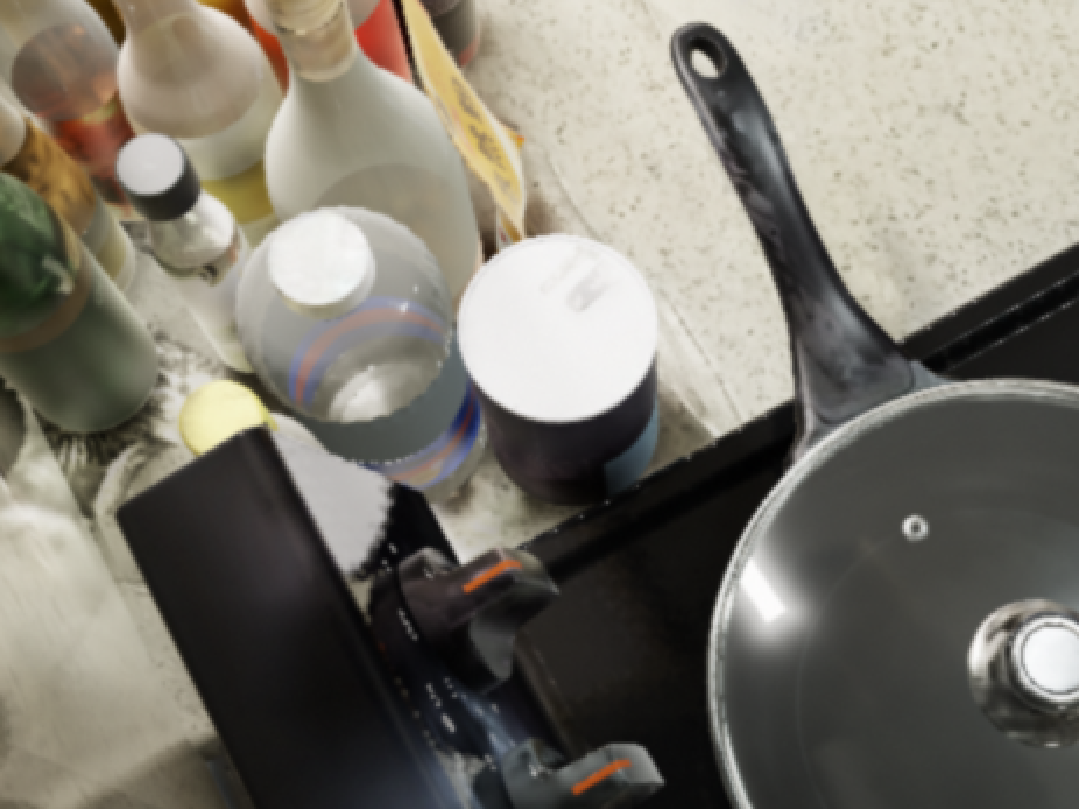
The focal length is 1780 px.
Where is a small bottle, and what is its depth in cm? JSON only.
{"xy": [171, 187], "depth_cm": 71.9}
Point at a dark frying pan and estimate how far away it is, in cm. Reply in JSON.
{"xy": [872, 362], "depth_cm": 78.5}
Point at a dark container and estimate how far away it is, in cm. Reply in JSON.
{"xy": [586, 397], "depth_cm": 75.9}
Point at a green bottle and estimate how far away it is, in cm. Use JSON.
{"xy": [50, 353], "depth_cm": 79.4}
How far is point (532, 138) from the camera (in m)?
0.953
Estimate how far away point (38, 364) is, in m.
0.800
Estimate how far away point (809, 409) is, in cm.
77.9
